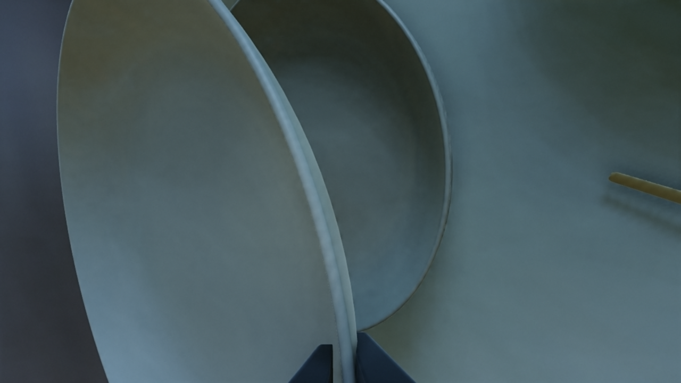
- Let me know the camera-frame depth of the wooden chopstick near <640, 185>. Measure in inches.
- 4.9 in
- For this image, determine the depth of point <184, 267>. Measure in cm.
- 15.2 cm
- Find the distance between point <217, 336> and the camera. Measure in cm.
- 14.2 cm
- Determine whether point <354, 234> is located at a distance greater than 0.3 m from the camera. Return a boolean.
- false
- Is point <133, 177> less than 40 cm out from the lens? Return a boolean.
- true
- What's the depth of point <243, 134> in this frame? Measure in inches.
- 4.2 in
